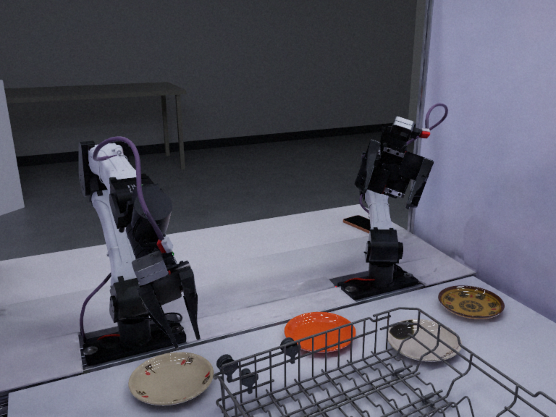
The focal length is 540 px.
Q1. Identify whichever of the spot at 371,219 and the beige plate seen at 173,373 lies farther from the camera. Format: JSON
A1. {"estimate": "spot at 371,219"}

Q2. What's the distance to the grey wire dish rack seen at 228,368 from the camera position? Use metres. Format: JSON
A2. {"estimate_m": 0.92}

Q3. Estimate how far from the lens the brown patterned plate seen at 487,308 is. Use metres. Format: JSON
A3. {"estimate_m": 1.26}

Q4. please estimate depth for the spot at 394,239
Use metres. Format: JSON
A4. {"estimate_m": 1.30}

Q5. How far from the beige plate seen at 173,373 is the spot at 148,300? Use metres. Format: JSON
A5. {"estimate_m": 0.28}

Q6. how far between the grey wire dish rack seen at 228,368 and the brown patterned plate seen at 487,308
Use metres. Format: JSON
A6. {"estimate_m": 0.67}

Q7. For this image, is the spot at 400,145 less than 2 m away from the camera? Format: JSON
A7. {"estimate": true}

